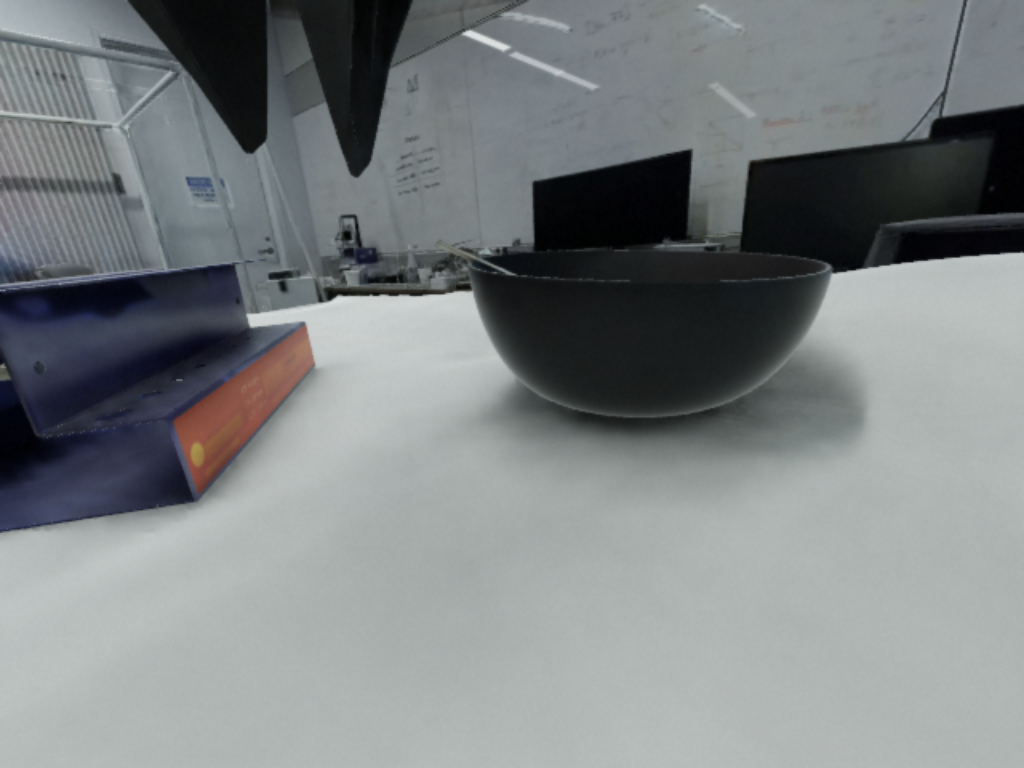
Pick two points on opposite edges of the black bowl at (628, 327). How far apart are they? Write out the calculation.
Actual size ≈ 13.1 cm
Edge pixels: (486, 333), (808, 333)
Size in pixels = 808 - 486 = 322 px
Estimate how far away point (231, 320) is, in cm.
29.0
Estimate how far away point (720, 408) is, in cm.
20.8
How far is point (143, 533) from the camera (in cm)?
14.6
